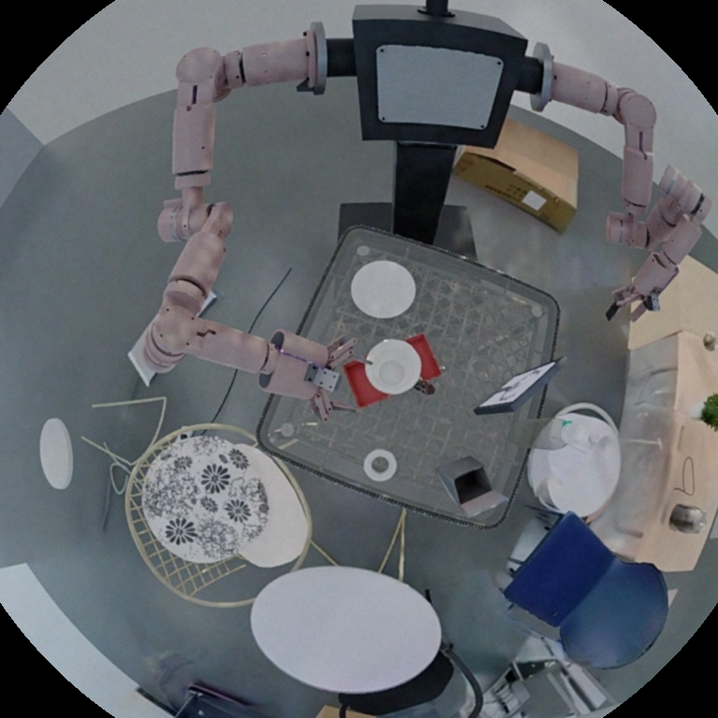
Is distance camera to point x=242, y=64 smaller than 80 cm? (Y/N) Y
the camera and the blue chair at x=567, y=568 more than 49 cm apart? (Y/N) Y
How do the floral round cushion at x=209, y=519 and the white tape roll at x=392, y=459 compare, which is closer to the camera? the white tape roll
